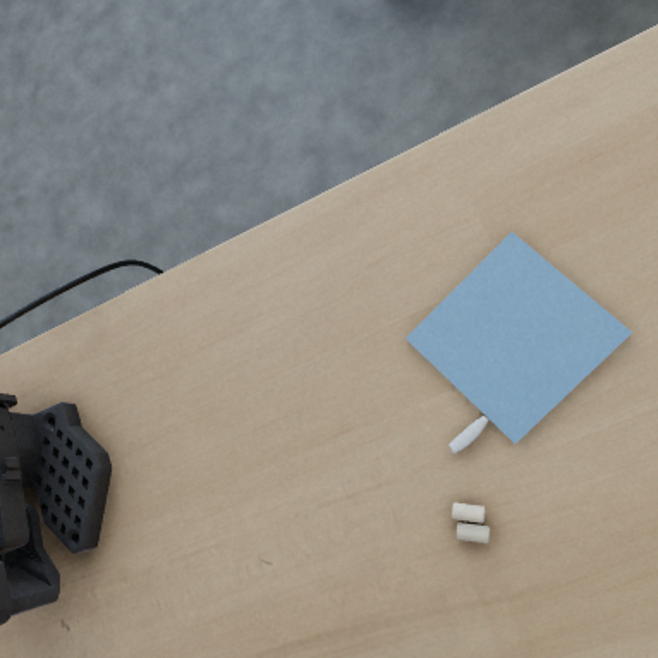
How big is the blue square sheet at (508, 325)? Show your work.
True span ≈ 7.6 cm
Edge pixels: (463, 280), (573, 389)
Apparent span = √((573 - 463)² + (389 - 280)²) = 155 px
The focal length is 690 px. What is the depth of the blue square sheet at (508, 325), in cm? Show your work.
Depth = focal length × true span / apparent span = 690 × 7.6 / 155 = 33.8 cm
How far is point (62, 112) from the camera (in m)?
1.404
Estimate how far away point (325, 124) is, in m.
1.217
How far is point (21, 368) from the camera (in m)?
0.439
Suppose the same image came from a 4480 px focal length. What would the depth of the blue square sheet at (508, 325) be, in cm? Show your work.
Depth = focal length × true span / apparent span = 4480 × 7.6 / 155 = 219.7 cm
